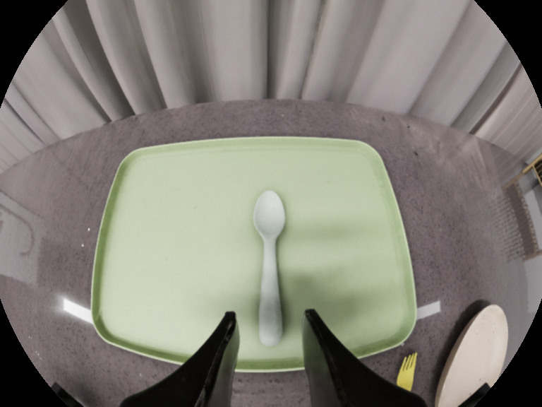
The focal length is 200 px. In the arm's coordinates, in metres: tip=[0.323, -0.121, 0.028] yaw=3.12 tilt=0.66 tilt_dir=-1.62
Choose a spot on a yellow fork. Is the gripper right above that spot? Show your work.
Yellow fork: pixel (405, 379)
Going straight down, the gripper lands at: (269, 308)
Error right in the image ≈ 0.156 m
Error up in the image ≈ -0.114 m
Image right, in the arm's axes = (cos(yaw), sin(yaw)) = (cos(3.12), sin(3.12)) = (-1.000, 0.022)
Image up, in the arm's axes = (-sin(yaw), cos(yaw)) = (-0.022, -1.000)
Move = error right × image right + error up × image up = 0.156 × (-1.000, 0.022) + (-0.114) × (-0.022, -1.000) = (-0.153, 0.117) m
New position = tip + move = (0.323, -0.121) + (-0.153, 0.117) = (0.170, -0.004) m
Distance to move = √((-0.153)² + 0.117²) = 0.193 m
Lined up (within 0.02 m)? 0.193 ≥ 0.02, so no
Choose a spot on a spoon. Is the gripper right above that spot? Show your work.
Spoon: pixel (272, 219)
Going straight down, the gripper lands at: (269, 308)
Error right in the image ≈ 0.003 m
Error up in the image ≈ 0.090 m
Image right, in the arm's axes = (cos(yaw), sin(yaw)) = (cos(3.12), sin(3.12)) = (-1.000, 0.022)
Image up, in the arm's axes = (-sin(yaw), cos(yaw)) = (-0.022, -1.000)
Move = error right × image right + error up × image up = 0.003 × (-1.000, 0.022) + 0.090 × (-0.022, -1.000) = (-0.005, -0.090) m
New position = tip + move = (0.323, -0.121) + (-0.005, -0.090) = (0.318, -0.211) m
Distance to move = √((-0.005)² + (-0.090)²) = 0.090 m
Lined up (within 0.02 m)? 0.090 ≥ 0.02, so no
